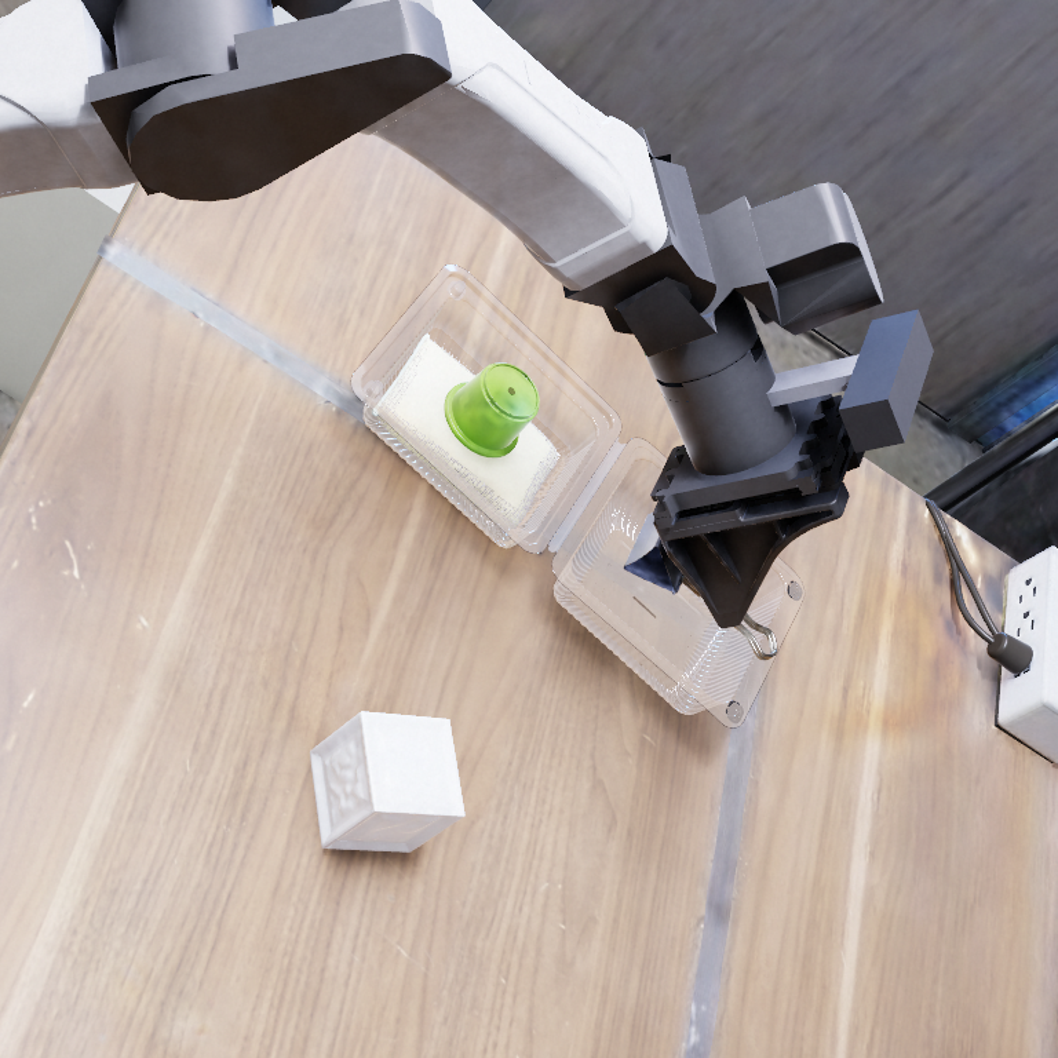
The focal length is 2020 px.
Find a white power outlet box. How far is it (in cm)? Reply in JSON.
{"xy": [1028, 621], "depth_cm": 138.9}
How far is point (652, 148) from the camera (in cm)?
276.6
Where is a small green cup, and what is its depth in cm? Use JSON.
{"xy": [498, 426], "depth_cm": 115.2}
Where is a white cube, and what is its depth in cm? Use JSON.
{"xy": [411, 790], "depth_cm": 99.1}
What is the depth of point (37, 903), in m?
0.91
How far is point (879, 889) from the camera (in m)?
1.23
